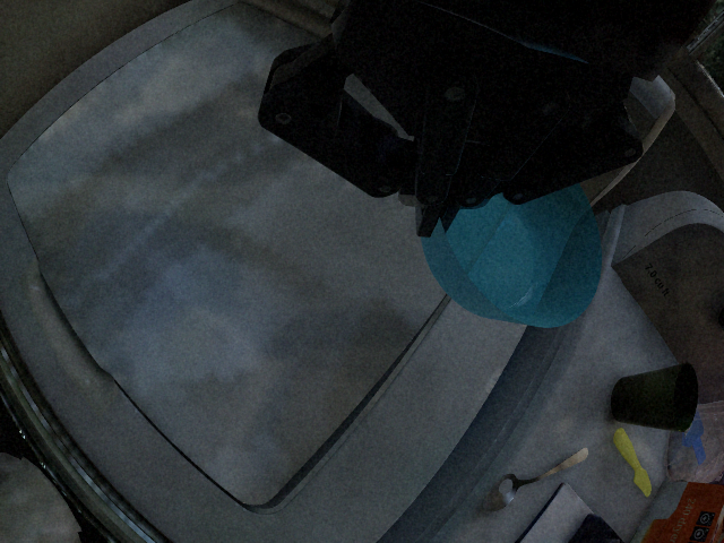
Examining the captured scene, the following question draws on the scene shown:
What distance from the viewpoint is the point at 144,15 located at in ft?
1.198

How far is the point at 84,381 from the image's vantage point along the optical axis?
0.700 feet

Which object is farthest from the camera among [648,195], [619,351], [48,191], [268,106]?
[648,195]

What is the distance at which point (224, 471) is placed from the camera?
0.217m

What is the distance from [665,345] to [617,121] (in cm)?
49.3

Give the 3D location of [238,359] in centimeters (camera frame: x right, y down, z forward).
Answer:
(-9.7, 6.9, 24.2)

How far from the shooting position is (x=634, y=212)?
368 mm

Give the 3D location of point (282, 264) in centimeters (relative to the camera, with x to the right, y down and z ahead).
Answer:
(-6.6, -0.6, 26.8)

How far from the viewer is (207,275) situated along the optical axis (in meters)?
0.253

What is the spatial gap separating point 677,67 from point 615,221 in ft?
0.965

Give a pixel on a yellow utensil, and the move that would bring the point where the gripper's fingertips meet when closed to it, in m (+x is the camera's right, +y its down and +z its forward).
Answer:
[620, 442], offset (0.282, 0.237, 0.112)

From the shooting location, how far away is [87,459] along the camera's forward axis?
198 millimetres

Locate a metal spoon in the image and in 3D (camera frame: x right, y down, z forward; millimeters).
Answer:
[498, 502], at (127, 216, 239)

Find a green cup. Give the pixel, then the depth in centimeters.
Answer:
(655, 389), 23.5 centimeters

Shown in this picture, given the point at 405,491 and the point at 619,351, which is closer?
the point at 405,491

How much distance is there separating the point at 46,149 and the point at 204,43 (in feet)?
0.811

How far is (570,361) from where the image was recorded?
30.0cm

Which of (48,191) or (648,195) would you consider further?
(648,195)

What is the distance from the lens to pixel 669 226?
0.287 metres

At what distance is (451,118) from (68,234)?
35.4 centimetres
